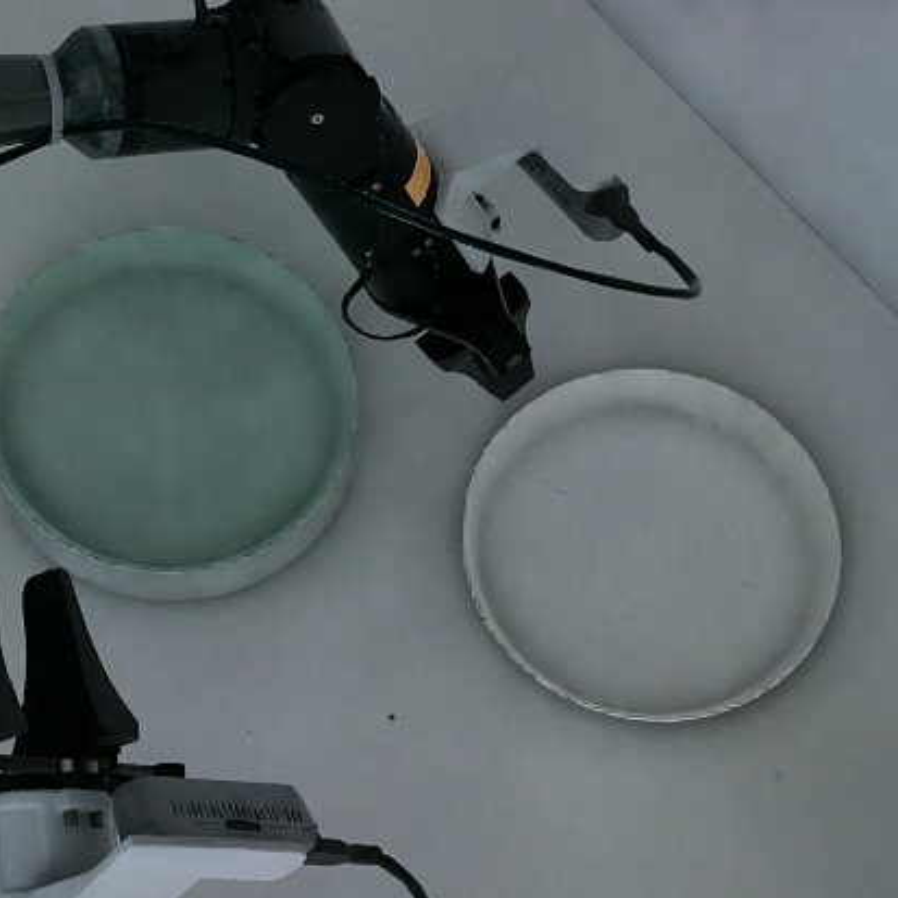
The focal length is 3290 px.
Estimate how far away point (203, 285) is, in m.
1.64
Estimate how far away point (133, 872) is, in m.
1.16
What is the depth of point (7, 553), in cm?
161.3
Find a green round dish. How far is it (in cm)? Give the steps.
Position in the image: (222, 435)
Endpoints: (125, 569), (209, 230)
Apparent size = √((209 - 125)² + (569 - 230)²) = 349 px
Actual size ≈ 17.9 cm
Depth = focal length × actual size / apparent size = 3290 × 17.9 / 349 = 168.7 cm
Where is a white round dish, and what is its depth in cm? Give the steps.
Position in the image: (638, 588)
Endpoints: (517, 412), (783, 678)
Apparent size = √((783 - 517)² + (678 - 412)²) = 376 px
Actual size ≈ 18.4 cm
Depth = focal length × actual size / apparent size = 3290 × 18.4 / 376 = 161.0 cm
